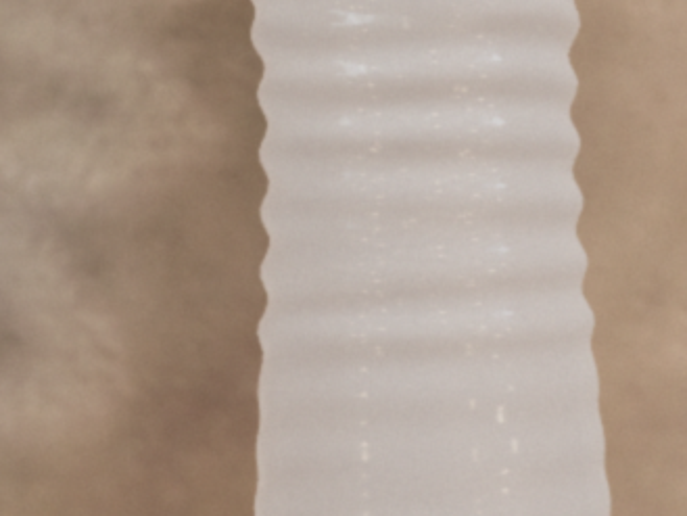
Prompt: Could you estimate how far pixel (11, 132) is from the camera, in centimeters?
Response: 25.1 centimeters

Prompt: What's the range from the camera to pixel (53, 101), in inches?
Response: 9.9 inches

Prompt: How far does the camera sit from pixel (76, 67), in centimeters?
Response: 25.1 centimeters

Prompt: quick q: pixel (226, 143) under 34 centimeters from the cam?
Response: Yes

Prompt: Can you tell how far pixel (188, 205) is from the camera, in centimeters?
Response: 25.1 centimeters

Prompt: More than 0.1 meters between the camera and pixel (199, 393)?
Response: Yes

